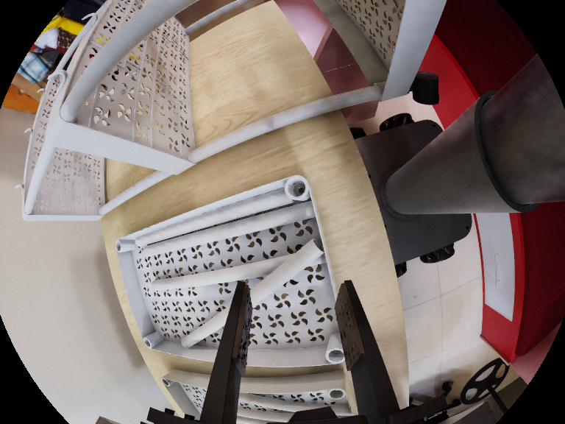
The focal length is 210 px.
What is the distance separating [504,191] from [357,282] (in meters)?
0.203

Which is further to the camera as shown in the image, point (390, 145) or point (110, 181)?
point (390, 145)

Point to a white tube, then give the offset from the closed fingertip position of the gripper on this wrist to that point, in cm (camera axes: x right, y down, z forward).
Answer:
(257, 271), offset (-3.3, 1.3, 9.6)

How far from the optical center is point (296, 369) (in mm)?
219

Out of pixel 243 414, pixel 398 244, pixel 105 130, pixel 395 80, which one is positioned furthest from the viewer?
pixel 398 244

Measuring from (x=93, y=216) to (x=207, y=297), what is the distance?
0.310 meters

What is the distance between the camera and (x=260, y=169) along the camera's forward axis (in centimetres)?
23.5

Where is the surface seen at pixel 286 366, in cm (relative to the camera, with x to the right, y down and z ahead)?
(0.4, 17.0, 18.5)

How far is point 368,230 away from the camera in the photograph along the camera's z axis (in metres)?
0.201

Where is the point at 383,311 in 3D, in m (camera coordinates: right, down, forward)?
(0.112, 0.111, 0.193)

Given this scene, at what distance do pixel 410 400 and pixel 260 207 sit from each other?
5.441 feet

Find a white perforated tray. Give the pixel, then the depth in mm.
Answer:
(308, 384), 191 mm

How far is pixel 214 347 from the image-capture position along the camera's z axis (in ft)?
0.814

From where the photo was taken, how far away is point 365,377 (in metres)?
0.063

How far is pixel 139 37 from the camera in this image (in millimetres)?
62

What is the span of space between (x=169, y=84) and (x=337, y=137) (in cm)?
23.6

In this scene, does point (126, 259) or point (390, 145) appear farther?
point (390, 145)

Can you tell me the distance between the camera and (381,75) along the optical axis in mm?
195

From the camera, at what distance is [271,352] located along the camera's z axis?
0.218 metres
